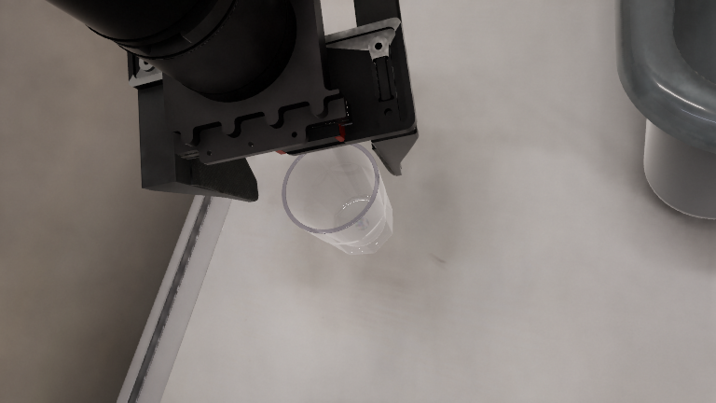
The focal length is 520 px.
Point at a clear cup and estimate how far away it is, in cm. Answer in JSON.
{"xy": [335, 186], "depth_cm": 37.6}
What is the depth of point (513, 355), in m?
0.326
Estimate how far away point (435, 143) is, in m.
0.400
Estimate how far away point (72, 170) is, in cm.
37.4
